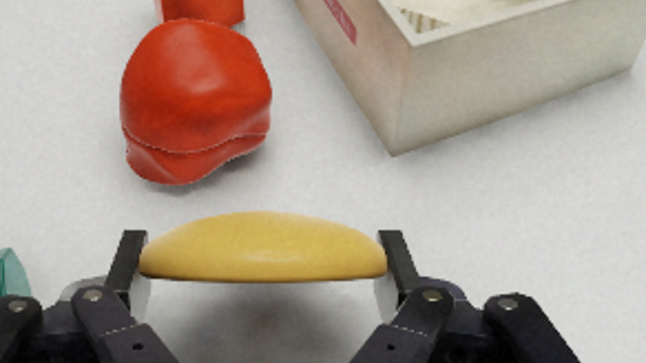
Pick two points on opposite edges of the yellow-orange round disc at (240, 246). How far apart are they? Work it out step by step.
Real span ≈ 6.4 cm
Opposite edges: (143, 246), (380, 246)
Span in the image = 380 - 143 = 237 px
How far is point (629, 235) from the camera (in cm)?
24.3
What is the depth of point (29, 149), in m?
0.284
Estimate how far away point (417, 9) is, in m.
0.325
